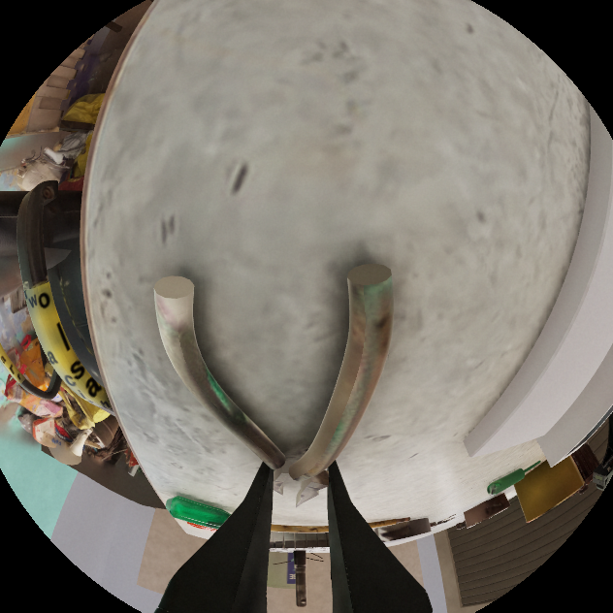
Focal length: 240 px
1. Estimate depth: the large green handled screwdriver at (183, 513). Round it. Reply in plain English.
About 14 cm from the camera.
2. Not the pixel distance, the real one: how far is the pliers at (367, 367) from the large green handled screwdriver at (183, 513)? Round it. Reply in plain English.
I'd say 24 cm.
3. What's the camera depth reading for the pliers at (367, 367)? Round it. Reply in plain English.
It's 5 cm away.
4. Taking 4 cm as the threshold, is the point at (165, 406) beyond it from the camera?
Yes.
